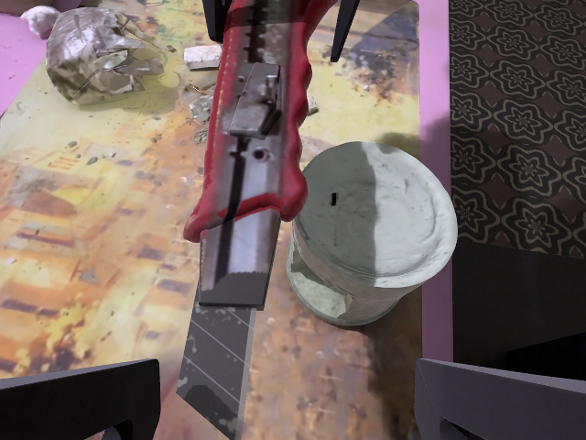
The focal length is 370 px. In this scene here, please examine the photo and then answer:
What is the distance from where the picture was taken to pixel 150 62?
320 millimetres

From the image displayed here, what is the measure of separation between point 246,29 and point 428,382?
0.477 ft

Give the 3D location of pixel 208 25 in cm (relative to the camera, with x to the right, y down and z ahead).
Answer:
(-3.5, -8.1, 15.3)

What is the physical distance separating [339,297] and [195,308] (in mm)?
136

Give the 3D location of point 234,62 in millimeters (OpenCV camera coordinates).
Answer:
(-23, -62, 145)

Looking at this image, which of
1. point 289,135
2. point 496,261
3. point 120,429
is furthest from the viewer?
point 496,261

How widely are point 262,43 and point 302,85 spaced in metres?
0.03

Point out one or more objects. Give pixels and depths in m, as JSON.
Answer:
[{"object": "red utility knife", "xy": [237, 277], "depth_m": 0.107}, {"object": "small off-white block", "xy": [204, 60], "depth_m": 0.320}, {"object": "pale green cylindrical container", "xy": [376, 249], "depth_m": 0.176}]

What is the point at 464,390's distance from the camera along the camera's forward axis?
6.2 cm

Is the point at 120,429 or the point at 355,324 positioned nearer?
the point at 120,429

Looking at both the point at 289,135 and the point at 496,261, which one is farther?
the point at 496,261

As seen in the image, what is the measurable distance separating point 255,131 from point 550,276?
89.2cm

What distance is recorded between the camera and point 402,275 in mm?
164

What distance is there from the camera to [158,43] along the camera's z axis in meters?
0.32

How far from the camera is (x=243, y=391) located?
0.313ft

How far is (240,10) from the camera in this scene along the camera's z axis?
0.16m

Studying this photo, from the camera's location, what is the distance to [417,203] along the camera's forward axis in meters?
0.19

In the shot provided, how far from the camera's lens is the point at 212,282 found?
106 mm
